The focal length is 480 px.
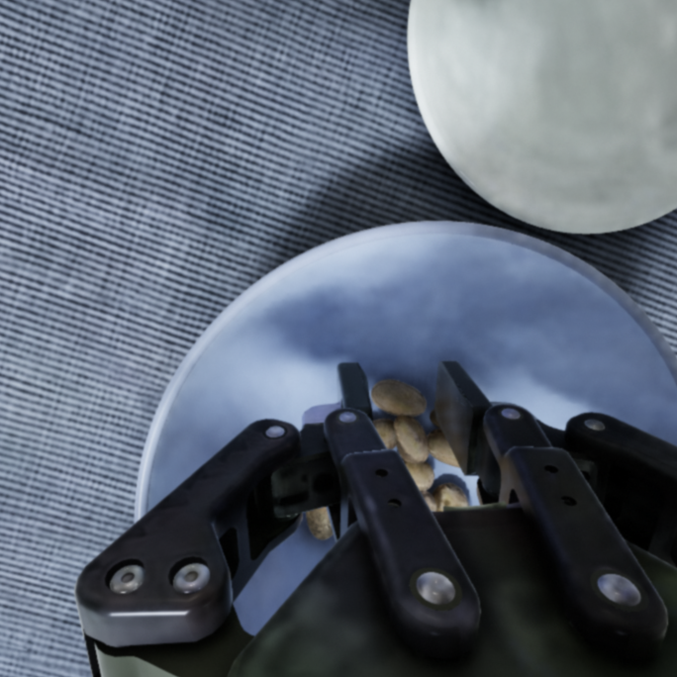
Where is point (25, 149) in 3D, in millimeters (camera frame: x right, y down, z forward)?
(-114, -69, 171)

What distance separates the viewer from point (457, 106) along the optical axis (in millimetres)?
181

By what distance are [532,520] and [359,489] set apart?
0.101 feet

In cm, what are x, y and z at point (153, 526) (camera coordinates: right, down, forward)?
(-3.3, 3.3, 8.5)

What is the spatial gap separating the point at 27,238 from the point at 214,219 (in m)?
0.069

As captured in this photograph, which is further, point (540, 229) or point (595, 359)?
point (540, 229)

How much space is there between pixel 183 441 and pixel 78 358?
0.242ft

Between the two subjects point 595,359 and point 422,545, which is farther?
point 595,359

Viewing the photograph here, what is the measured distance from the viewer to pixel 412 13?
17.0cm

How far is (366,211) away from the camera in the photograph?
0.189 meters

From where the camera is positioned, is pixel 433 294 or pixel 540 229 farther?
pixel 540 229

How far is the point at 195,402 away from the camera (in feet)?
0.450

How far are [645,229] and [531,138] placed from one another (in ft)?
0.204

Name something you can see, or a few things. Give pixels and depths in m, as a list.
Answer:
- beans (400, 402): 0.182 m

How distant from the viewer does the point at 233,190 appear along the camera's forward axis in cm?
18.2

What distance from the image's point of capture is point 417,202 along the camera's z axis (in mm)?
190

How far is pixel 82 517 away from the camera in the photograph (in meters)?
0.187

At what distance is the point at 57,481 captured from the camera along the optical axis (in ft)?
0.608
